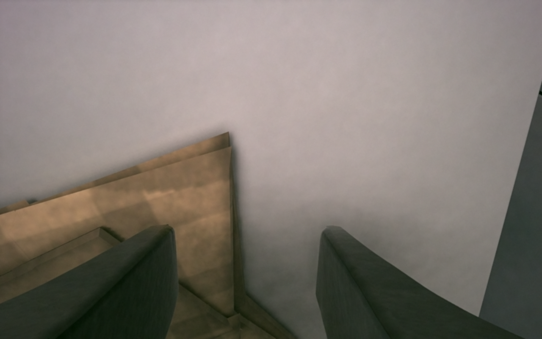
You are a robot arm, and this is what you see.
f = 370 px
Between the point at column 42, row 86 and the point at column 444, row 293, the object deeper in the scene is the point at column 444, row 293.
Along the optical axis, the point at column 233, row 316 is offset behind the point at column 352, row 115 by 1.1 inches.
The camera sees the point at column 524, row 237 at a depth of 15.4 inches.
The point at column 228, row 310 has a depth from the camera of 6.1 inches.
